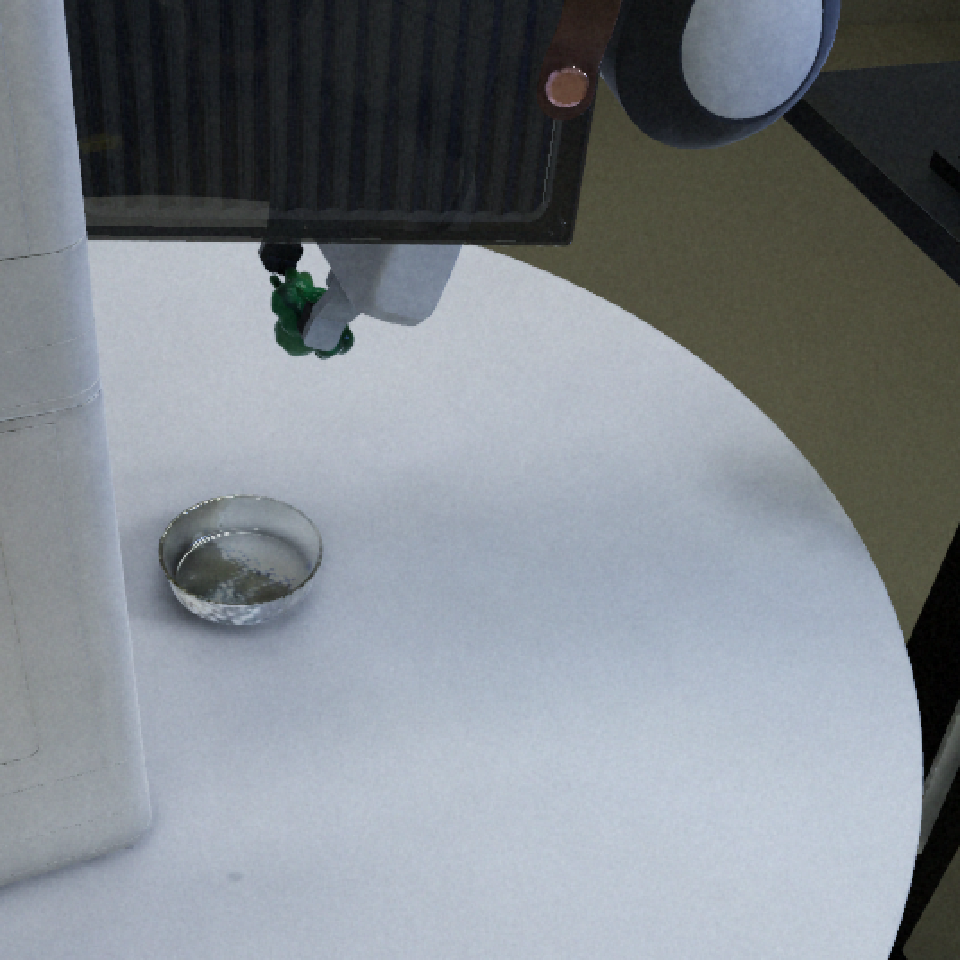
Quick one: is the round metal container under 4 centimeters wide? No.
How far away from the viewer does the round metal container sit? About 83.7 centimeters.
